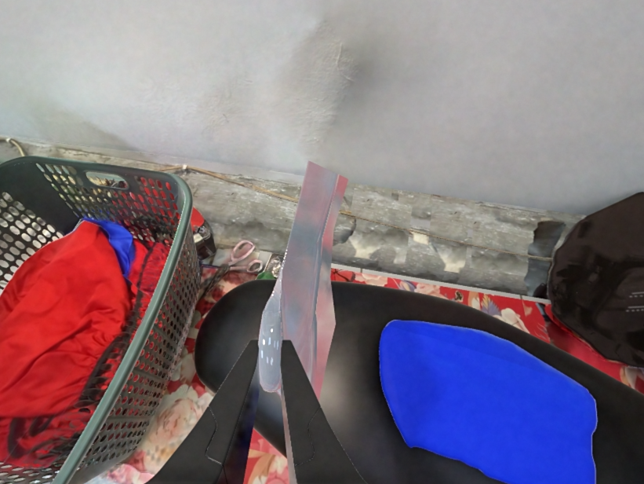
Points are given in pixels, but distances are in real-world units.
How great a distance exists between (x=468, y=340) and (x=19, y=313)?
832 millimetres

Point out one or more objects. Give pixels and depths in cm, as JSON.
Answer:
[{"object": "blue cloth", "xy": [509, 428], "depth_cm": 41.6}, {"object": "plastic sleeve", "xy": [292, 308], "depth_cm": 16.2}, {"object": "pink scissors", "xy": [221, 275], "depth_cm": 79.2}, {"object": "grey plastic basket", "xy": [30, 187], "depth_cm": 61.3}]

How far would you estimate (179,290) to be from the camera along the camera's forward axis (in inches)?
22.74

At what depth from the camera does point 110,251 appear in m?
0.644

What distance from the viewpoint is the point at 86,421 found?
1.600ft

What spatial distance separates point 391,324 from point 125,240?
59.8 centimetres

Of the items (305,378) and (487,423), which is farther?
(487,423)

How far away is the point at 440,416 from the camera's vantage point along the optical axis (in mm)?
412

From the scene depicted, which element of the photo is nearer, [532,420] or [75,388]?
[532,420]

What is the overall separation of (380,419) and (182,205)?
1.680 ft

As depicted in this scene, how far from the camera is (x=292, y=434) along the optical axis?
0.290 feet

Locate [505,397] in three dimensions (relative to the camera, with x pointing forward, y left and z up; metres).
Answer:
(0.434, -0.231, -0.199)

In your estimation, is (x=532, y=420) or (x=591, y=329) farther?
(x=591, y=329)

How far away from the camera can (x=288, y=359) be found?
11.6cm

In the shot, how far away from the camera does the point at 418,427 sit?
40.5cm

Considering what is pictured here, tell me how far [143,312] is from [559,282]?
91.6 centimetres

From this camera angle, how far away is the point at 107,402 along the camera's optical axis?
382 millimetres

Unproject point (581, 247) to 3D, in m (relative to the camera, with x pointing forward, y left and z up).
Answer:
(0.771, -0.575, -0.013)
